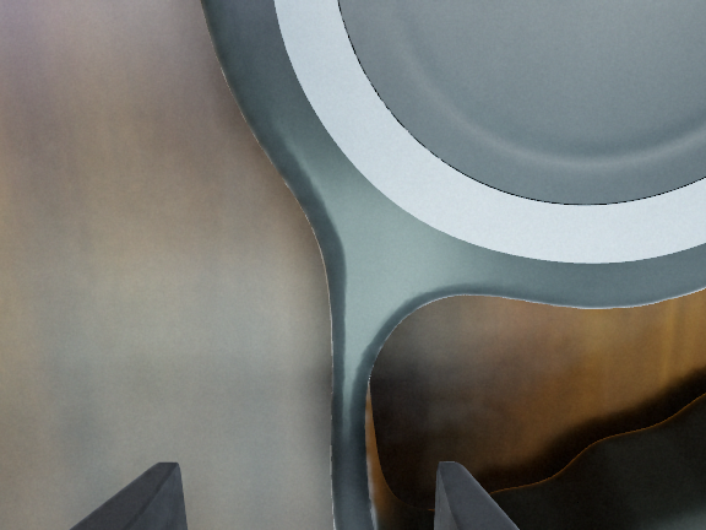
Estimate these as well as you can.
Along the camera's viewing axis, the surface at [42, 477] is 15.6 cm out.
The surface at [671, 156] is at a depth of 9.2 cm.
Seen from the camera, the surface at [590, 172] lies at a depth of 9.3 cm.
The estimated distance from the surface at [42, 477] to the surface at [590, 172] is 11.6 cm.
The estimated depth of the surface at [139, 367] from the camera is 14.8 cm.
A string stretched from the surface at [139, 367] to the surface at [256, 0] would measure 7.9 cm.
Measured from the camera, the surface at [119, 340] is 14.6 cm away.
